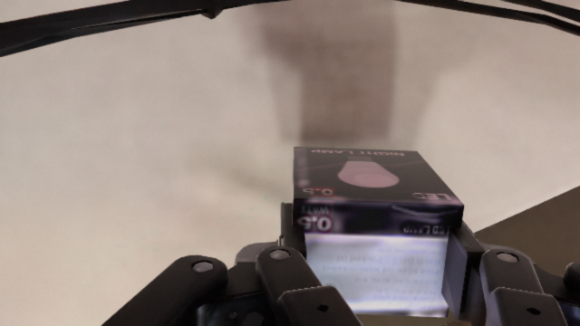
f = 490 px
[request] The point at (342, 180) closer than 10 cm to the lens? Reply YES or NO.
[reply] NO
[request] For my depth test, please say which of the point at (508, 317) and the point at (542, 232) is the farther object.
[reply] the point at (542, 232)
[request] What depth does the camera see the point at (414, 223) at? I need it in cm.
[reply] 14.4 cm
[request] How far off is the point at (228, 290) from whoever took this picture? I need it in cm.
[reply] 11.6 cm
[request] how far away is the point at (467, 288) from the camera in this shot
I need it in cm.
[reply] 13.3 cm
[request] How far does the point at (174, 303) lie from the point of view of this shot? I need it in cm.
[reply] 10.0 cm
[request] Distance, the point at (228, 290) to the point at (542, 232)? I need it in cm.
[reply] 62.2 cm
